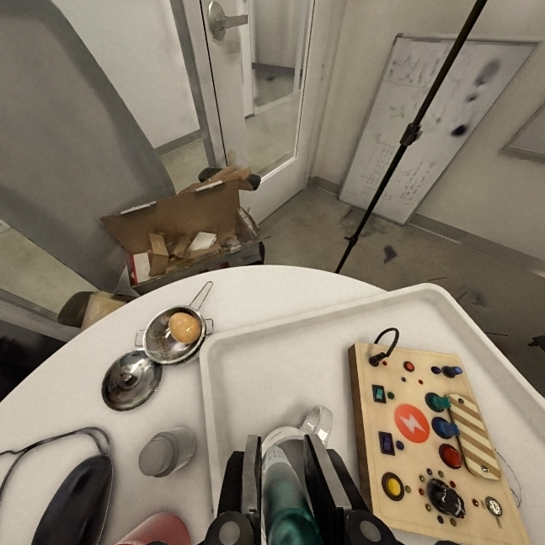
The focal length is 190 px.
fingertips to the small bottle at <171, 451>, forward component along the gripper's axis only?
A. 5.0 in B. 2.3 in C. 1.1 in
A
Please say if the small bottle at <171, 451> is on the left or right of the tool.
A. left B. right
A
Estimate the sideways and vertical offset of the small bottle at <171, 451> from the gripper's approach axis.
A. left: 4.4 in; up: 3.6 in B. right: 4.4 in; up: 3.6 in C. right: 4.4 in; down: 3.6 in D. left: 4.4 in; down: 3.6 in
D
